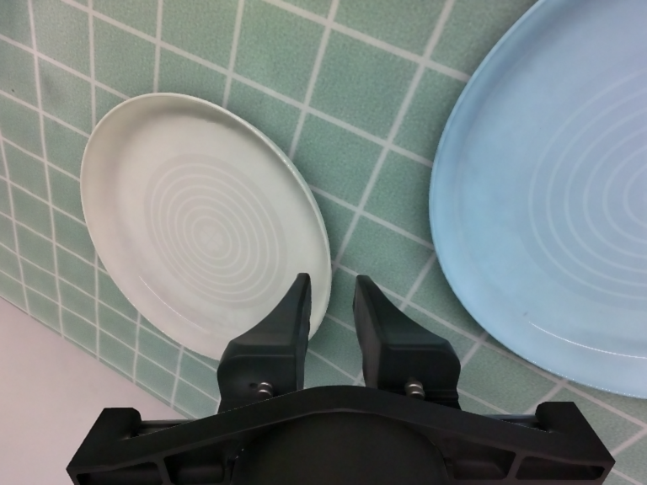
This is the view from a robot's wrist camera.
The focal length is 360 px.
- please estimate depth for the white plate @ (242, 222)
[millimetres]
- 229 millimetres
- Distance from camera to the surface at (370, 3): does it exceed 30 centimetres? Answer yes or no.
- no
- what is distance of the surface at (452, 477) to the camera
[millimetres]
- 99 millimetres
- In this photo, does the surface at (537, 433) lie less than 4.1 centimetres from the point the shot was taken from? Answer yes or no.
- no
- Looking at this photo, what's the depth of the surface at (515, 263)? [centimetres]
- 18 centimetres
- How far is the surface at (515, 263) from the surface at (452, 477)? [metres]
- 0.11 metres
